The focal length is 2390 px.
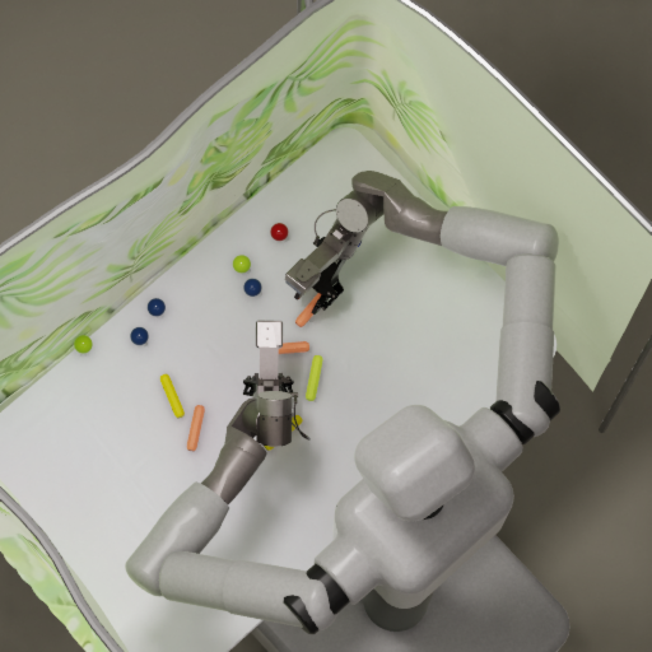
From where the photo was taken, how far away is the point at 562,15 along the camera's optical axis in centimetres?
537.2

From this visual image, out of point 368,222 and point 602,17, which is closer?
point 368,222

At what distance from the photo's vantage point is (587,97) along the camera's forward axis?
17.454 ft

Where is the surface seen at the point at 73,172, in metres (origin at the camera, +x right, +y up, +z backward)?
(-0.554, 0.336, -5.248)

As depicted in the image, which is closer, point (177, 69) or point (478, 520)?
point (478, 520)

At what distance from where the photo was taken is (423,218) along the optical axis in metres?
4.097

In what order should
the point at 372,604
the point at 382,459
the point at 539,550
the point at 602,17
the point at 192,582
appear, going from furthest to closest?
the point at 602,17 → the point at 539,550 → the point at 372,604 → the point at 192,582 → the point at 382,459

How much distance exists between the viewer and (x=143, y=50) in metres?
5.329

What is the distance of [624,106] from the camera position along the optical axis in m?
5.316

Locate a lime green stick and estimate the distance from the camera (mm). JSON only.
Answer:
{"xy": [317, 362], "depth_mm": 4358}

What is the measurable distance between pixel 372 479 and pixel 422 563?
21.9 centimetres

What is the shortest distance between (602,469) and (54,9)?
1.589m

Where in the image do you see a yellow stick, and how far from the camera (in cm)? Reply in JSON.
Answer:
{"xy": [166, 383], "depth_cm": 434.1}

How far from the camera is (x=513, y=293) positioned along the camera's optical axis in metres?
3.965

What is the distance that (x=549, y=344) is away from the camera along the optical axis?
12.915 ft

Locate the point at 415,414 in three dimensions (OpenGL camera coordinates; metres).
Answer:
(0.138, -0.136, -3.671)

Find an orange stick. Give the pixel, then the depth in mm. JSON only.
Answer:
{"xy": [198, 409], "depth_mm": 4329}

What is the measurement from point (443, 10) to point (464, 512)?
186.0 cm

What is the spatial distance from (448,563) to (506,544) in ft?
4.105

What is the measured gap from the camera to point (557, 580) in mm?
5025
